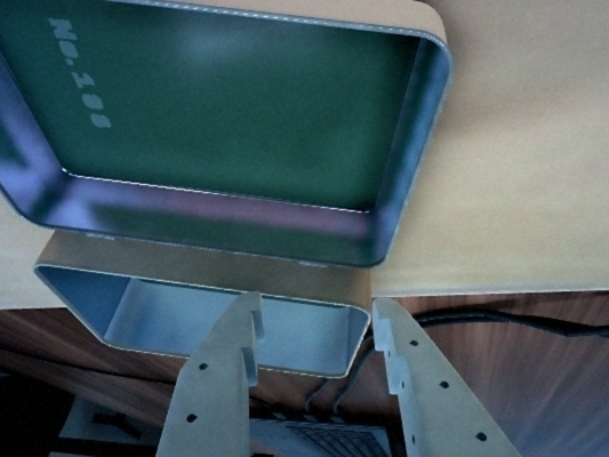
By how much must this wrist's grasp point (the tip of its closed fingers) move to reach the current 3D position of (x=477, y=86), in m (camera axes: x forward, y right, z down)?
(0.003, 0.043, -0.053)

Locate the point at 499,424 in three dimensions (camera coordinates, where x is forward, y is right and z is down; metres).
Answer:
(0.433, 0.213, 0.213)

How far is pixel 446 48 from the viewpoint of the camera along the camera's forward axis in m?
0.071

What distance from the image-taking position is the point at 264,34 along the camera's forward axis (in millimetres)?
95

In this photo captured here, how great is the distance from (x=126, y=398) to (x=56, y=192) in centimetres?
51.8

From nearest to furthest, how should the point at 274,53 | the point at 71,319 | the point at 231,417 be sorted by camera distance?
the point at 231,417 → the point at 274,53 → the point at 71,319

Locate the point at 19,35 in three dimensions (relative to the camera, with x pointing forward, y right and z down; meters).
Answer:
(0.104, -0.072, -0.049)

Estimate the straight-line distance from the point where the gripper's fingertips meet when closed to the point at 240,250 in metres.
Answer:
0.039

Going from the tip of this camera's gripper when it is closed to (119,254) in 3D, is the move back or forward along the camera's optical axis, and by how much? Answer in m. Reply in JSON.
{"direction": "forward", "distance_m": 0.030}

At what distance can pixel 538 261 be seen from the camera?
6.11 inches

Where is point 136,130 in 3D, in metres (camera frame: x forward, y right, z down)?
(0.123, -0.051, -0.030)

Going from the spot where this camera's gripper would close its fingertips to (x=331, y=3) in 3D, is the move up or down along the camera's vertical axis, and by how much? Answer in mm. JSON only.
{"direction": "up", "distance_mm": 59}

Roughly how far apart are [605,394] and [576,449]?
228 mm

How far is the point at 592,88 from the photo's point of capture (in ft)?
0.317

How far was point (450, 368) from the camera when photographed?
0.075 meters

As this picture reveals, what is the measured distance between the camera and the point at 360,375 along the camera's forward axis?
0.357m

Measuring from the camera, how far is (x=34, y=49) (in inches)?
4.19

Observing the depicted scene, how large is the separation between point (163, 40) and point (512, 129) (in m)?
0.094

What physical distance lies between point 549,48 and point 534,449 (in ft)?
1.911

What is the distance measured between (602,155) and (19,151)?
17.2 centimetres

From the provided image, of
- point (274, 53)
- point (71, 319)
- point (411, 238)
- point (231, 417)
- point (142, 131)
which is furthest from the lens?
point (71, 319)

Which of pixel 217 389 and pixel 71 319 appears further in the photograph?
pixel 71 319

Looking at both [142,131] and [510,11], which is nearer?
[510,11]

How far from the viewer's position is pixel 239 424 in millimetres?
66

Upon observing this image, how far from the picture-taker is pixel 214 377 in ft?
0.241
